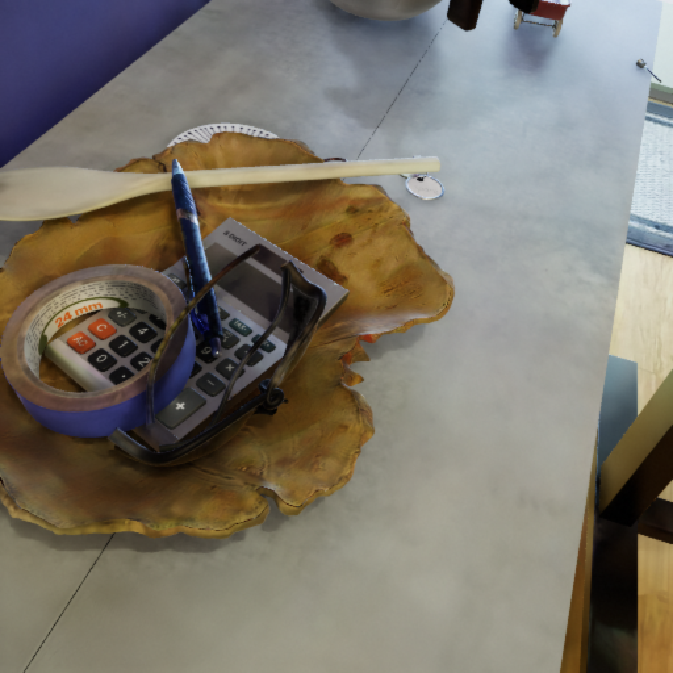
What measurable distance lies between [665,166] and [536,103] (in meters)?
1.578

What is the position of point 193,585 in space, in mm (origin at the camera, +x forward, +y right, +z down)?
(351, -68, 118)

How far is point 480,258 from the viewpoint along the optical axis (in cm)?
53.9

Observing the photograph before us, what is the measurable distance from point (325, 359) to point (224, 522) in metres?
0.117

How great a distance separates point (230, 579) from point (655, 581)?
1082 millimetres

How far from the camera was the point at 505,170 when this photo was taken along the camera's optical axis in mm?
619

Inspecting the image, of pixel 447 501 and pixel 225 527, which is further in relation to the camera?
pixel 447 501

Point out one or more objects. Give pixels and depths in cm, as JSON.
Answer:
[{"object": "blue pen", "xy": [187, 216], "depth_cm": 43.4}, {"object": "blue tape roll", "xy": [125, 398], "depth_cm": 34.9}, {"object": "wooden spoon", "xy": [44, 182], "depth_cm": 45.9}, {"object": "black glasses", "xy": [216, 433], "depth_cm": 33.0}]

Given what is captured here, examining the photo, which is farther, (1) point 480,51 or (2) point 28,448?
(1) point 480,51

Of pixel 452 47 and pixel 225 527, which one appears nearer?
pixel 225 527

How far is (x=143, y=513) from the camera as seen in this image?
319 mm

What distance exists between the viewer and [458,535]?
1.271 feet

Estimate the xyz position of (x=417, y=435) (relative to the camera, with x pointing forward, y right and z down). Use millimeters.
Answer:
(427, 47, 57)

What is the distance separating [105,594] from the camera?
1.125 feet

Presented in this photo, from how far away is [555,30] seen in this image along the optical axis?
0.788m

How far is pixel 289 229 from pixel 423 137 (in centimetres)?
20.6

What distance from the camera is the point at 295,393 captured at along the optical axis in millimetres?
398

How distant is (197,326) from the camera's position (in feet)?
1.305
